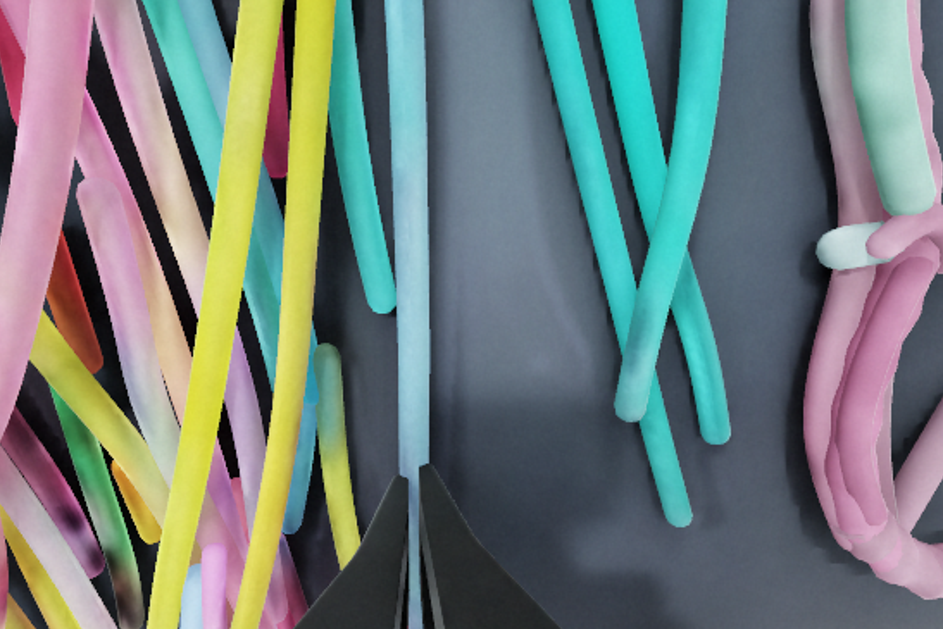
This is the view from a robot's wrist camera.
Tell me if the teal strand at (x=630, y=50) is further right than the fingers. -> yes
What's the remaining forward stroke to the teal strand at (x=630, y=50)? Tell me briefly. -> About 14mm.
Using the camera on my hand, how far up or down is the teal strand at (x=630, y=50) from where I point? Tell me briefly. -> 89mm up relative to the gripper axis.
